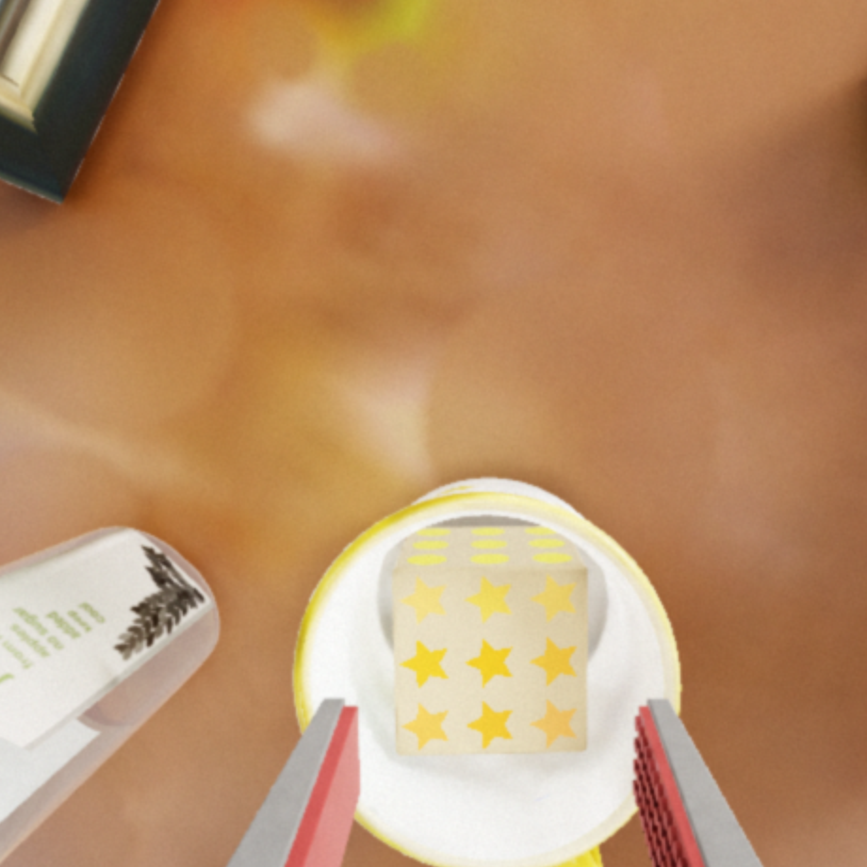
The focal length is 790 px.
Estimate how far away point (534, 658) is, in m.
0.228
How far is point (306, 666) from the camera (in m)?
0.208
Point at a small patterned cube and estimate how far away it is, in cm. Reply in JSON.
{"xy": [453, 619], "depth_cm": 22.6}
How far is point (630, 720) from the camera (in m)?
0.225
